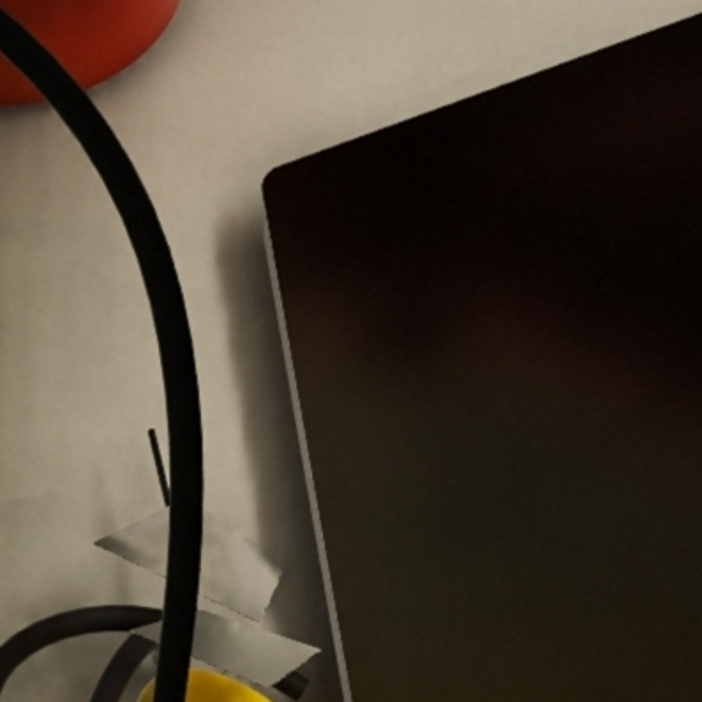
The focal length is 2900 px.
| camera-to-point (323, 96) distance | 685 mm |
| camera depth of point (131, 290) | 652 mm |
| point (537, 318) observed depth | 598 mm |
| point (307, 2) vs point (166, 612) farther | point (307, 2) |
